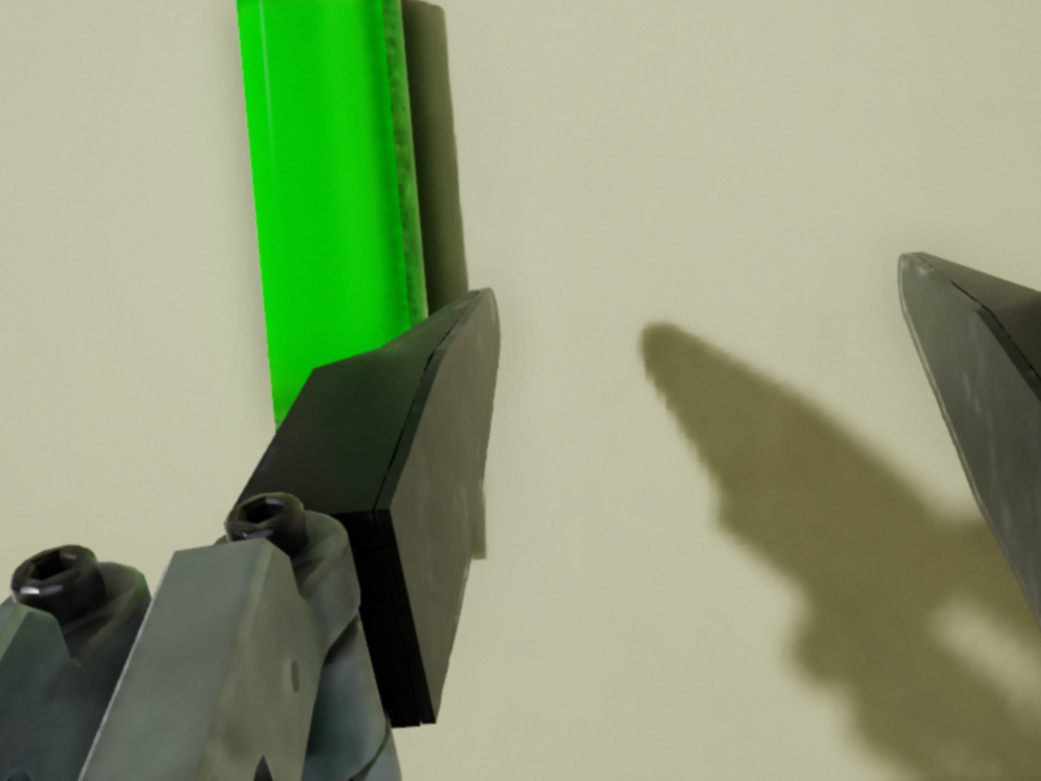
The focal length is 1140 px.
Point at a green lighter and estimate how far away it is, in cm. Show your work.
Pixel: (353, 94)
Opposite edges: (255, 211), (417, 197)
Size in the image = √((417 − 255)² + (211 − 197)²) = 163 px
Actual size ≈ 2.3 cm
Depth = focal length × actual size ÷ size in the image = 1140 × 2.3 ÷ 163 = 16.1 cm
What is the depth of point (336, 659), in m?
0.077
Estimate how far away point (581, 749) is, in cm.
17.3
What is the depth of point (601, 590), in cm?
17.2
